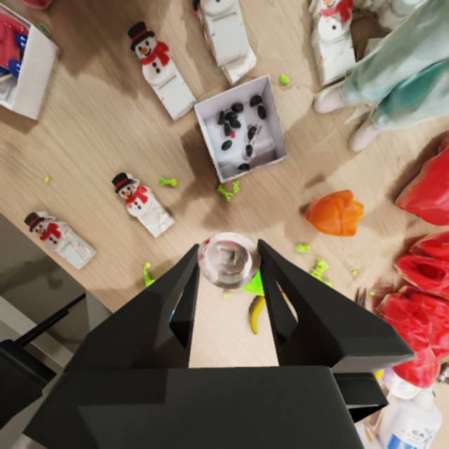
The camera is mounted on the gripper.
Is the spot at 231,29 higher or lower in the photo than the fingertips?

higher

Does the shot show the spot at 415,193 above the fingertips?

yes

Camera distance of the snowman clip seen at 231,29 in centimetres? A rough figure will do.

13

